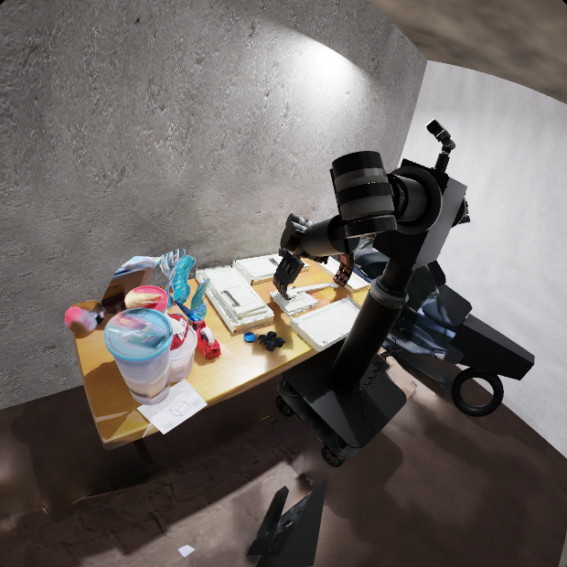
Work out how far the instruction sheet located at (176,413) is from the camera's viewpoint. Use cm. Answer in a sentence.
In this image, the depth of the instruction sheet located at (176,413) is roughly 82.8 cm.
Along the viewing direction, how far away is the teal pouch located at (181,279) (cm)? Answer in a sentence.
The teal pouch located at (181,279) is at a depth of 125.6 cm.
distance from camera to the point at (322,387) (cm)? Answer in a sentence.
The point at (322,387) is at a depth of 134.5 cm.
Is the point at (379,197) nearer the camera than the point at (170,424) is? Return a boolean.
True
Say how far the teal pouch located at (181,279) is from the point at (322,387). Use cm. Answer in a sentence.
distance from the teal pouch located at (181,279) to the point at (322,387) is roughly 89.1 cm
